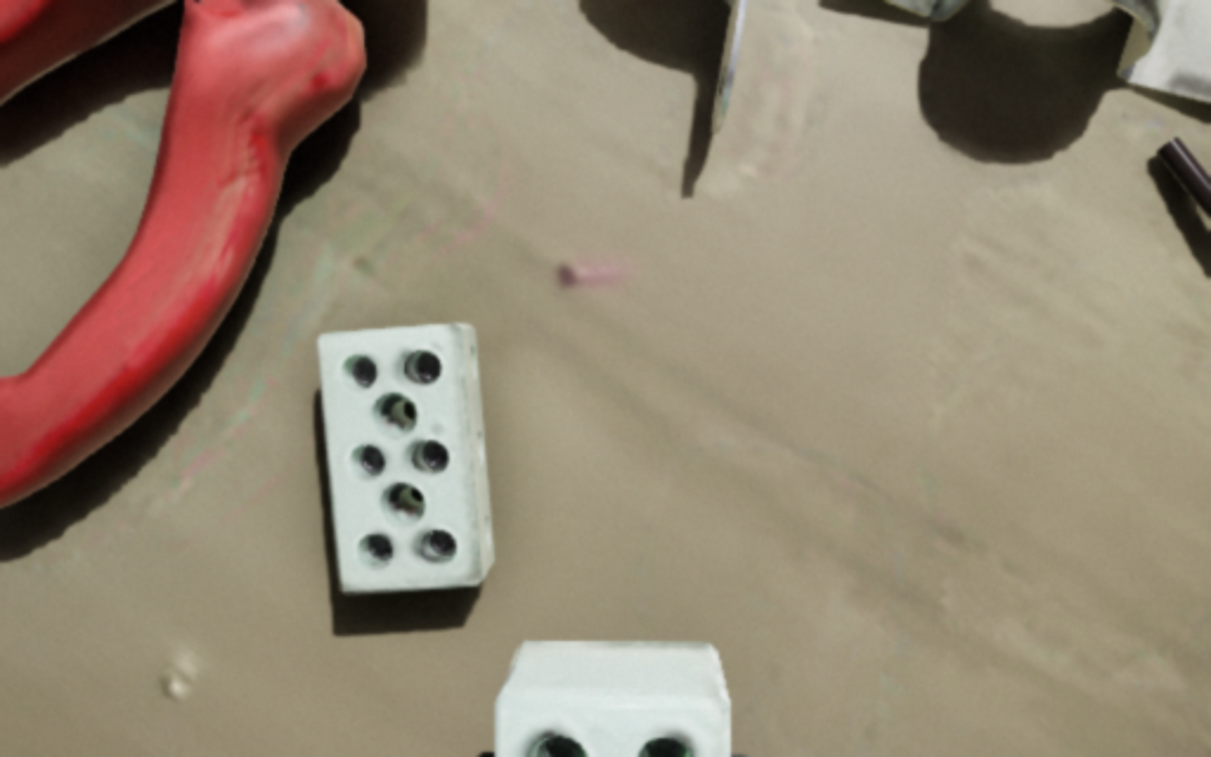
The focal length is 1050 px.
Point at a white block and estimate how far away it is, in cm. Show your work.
Position in the image: (457, 512)
Opposite edges: (395, 328), (417, 591)
Size in pixels = √((417 − 395)² + (591 − 328)²) = 264 px
True size ≈ 3.7 cm
Distance = focal length × true size ÷ size in pixels = 1050 × 3.7 ÷ 264 = 14.7 cm
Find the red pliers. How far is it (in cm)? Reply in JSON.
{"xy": [199, 180], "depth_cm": 14.2}
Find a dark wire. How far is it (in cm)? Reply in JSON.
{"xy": [1174, 147], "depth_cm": 15.4}
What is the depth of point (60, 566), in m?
0.165
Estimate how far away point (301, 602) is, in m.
0.165
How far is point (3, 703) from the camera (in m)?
0.166
